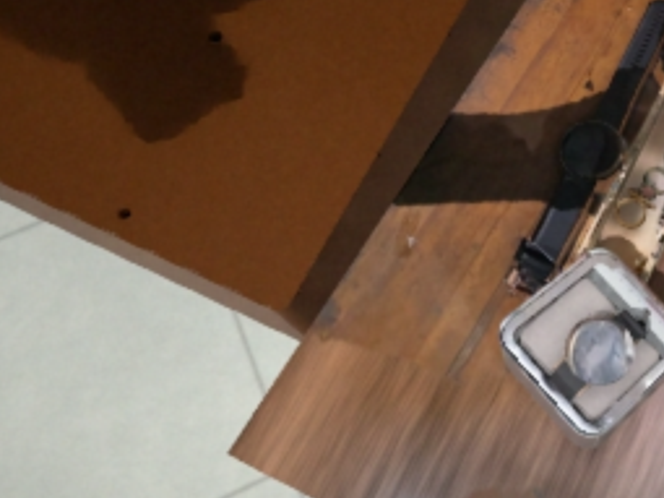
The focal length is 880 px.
Q: How far does the camera sit from the ring box seen at [649, 243]?
A: Somewhere near 57.4cm.
Q: Give me the depth of the spot at pixel [386, 202].
A: The depth is 83.0cm.
Q: What is the direct line distance between the ring box seen at [649, 243] and the spot at pixel [454, 149]?
A: Just about 15.8cm.
Q: Need depth of the open watch tin seen at [644, 311] from the camera.
A: Somewhere near 51.6cm.
Q: Which is at less depth: the spot at pixel [334, 43] or the black smartwatch seen at [605, 147]?
A: Going with the black smartwatch seen at [605, 147].
Q: Along the camera's depth axis, how much farther is the spot at pixel [287, 144] than the watch holder seen at [553, 335]?
A: Estimated 26.2cm.
